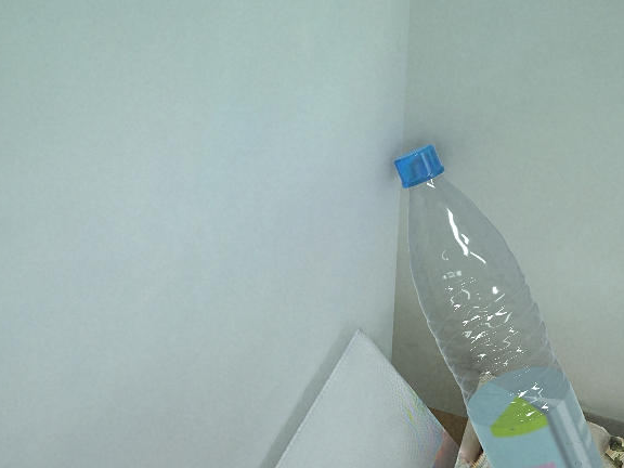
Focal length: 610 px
- For this image, determine the depth of the spot at (x=423, y=148).
- 42.7 centimeters
- What depth would a depth sensor at the camera report for the clear plastic water bottle located at (x=511, y=378)?
- 42.6 centimeters
- Could you tell me how far apart the spot at (x=573, y=429) and the clear plastic water bottle located at (x=511, y=378) really are?
- 6.4 centimeters
- Answer this for the image: the spot at (x=573, y=429) closer to the camera than the spot at (x=460, y=466)? Reply YES or NO.
- YES
- What's the length of the vector from the spot at (x=423, y=148) to the spot at (x=482, y=463)?
- 28.2 centimeters
- Let me check the distance from the spot at (x=460, y=466) to the spot at (x=498, y=433).
- 9.2 centimeters
- Depth-wise, which is further back, the spot at (x=482, y=463) or the spot at (x=544, y=431)?
- The spot at (x=482, y=463)
- Is the spot at (x=421, y=148) nearer than 100 centimeters to the camera or not? Reply YES or NO.
- YES
